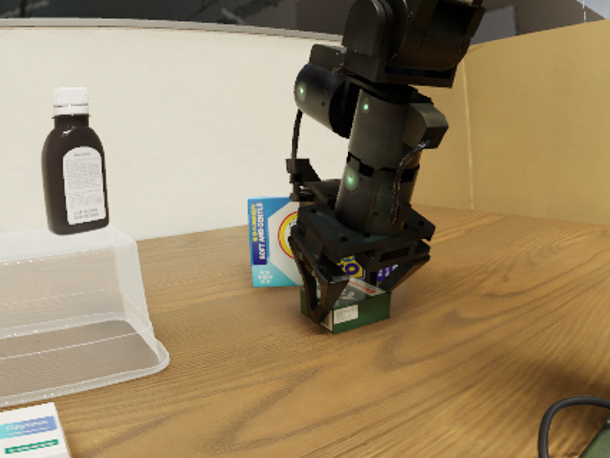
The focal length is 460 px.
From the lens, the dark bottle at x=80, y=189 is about 320 millimeters away.
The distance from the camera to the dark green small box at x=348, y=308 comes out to 388 millimeters.
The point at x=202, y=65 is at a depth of 784 millimeters.
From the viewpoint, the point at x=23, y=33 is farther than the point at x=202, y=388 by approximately 288 millimeters.
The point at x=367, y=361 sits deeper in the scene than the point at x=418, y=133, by 44 millimeters.
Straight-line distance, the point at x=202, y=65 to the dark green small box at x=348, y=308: 582 millimeters.
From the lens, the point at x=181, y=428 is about 257 millimeters away.
